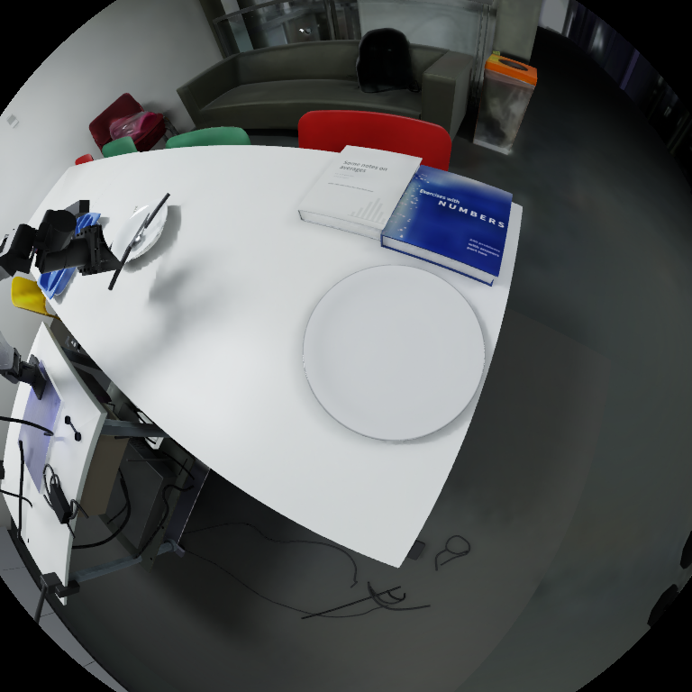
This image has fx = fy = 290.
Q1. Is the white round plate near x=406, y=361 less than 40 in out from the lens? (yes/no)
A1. Yes

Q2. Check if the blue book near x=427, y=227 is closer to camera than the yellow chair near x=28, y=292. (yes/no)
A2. Yes

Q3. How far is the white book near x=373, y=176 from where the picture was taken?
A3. 20.6 in

